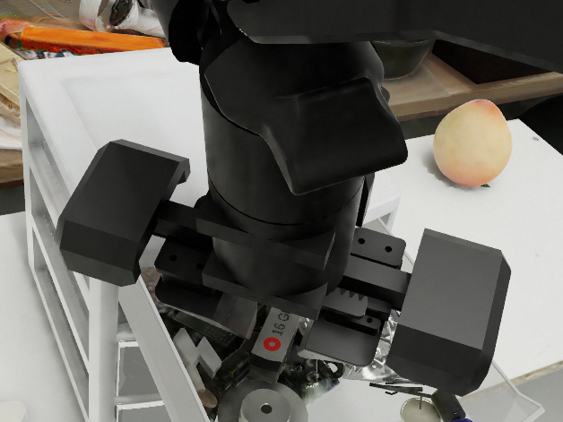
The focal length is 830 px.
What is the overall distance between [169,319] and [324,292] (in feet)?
0.457

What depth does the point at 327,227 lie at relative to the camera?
287mm

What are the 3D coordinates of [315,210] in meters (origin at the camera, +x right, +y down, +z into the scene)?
(0.011, 0.000, 0.273)

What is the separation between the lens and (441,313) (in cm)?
32.3

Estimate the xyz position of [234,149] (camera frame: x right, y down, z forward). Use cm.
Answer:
(-1.4, -1.9, 25.3)

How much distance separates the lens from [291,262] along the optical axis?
30.0 centimetres

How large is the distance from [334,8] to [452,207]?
0.612 meters

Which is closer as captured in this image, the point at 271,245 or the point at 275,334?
the point at 271,245

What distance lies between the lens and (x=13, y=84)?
2.913 feet

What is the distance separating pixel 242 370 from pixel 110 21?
0.772 meters

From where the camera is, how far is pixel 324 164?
8.86 inches

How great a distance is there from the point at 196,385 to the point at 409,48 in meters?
0.757

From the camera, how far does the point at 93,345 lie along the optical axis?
464mm

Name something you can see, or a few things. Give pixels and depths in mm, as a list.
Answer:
- flash disk [264,353]: 427 mm
- white virtual reality controller [114,17]: 1081 mm
- metal pulley [272,417]: 396 mm
- peach [469,132]: 762 mm

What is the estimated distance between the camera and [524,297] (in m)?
0.689

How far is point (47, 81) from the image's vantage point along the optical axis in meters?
0.516

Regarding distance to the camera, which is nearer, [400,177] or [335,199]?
[335,199]

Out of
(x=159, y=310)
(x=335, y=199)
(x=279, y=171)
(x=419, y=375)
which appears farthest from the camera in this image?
(x=159, y=310)
